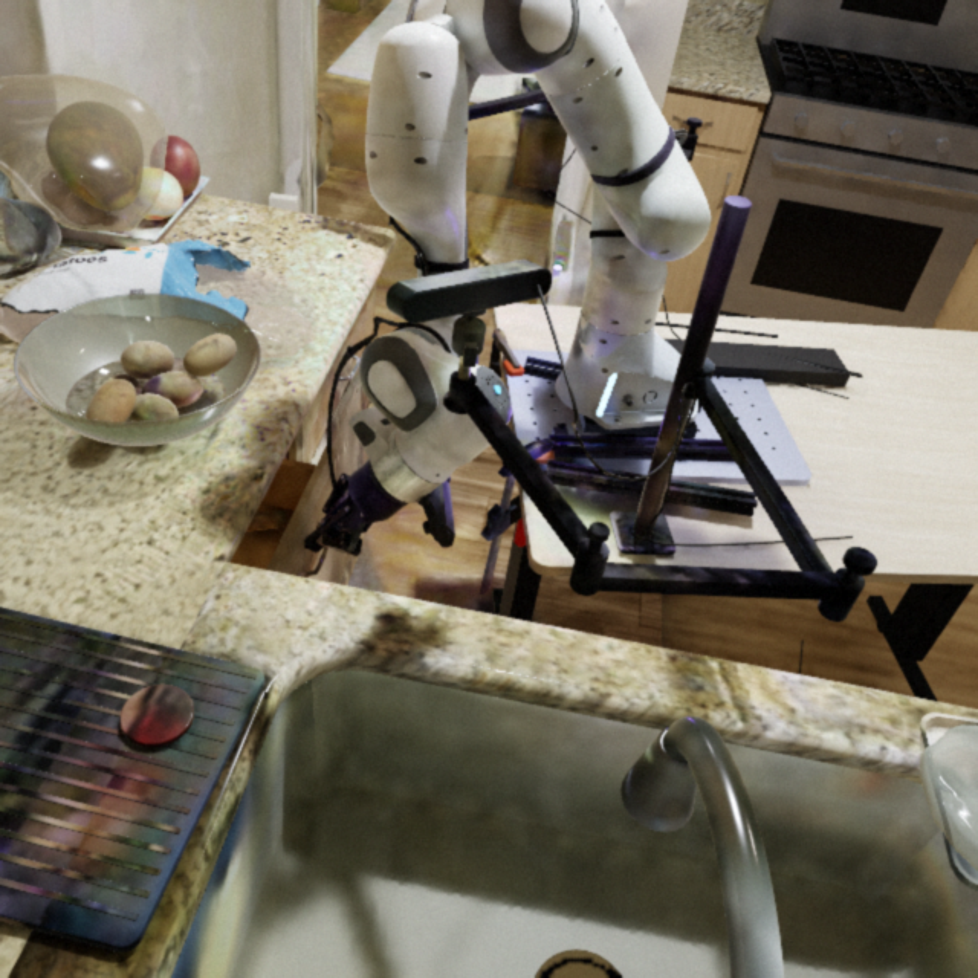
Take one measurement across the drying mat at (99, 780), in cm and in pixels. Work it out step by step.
Actual size ≈ 29.0 cm
Edge pixels: (62, 937), (133, 639)
Size in the image = √((133 - 62)² + (937 - 639)²) = 306 px
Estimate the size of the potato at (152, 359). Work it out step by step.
Actual size ≈ 7.2 cm
Edge pixels: (121, 359), (173, 359)
Size in the image = 173 - 121 = 52 px
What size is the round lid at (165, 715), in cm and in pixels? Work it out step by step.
Actual size ≈ 6.7 cm
Edge pixels: (121, 715), (194, 715)
Size in the image = 194 - 121 = 73 px
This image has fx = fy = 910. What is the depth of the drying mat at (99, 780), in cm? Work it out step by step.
Distance from the camera = focal length · actual size / size in the image = 910 · 29.0 / 306 = 86.2 cm
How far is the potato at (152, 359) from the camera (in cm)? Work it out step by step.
Distance from the camera = focal length · actual size / size in the image = 910 · 7.2 / 52 = 126.0 cm
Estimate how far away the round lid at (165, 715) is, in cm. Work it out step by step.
Distance from the camera = focal length · actual size / size in the image = 910 · 6.7 / 73 = 83.5 cm
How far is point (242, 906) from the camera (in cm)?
91.4
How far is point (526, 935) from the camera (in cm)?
100.9
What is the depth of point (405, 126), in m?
0.935
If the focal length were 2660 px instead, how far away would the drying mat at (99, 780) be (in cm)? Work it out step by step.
Distance from the camera = focal length · actual size / size in the image = 2660 · 29.0 / 306 = 252.1 cm
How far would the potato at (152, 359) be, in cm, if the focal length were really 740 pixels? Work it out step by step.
Distance from the camera = focal length · actual size / size in the image = 740 · 7.2 / 52 = 102.5 cm
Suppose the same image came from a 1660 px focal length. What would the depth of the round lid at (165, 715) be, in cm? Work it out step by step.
Distance from the camera = focal length · actual size / size in the image = 1660 · 6.7 / 73 = 152.4 cm
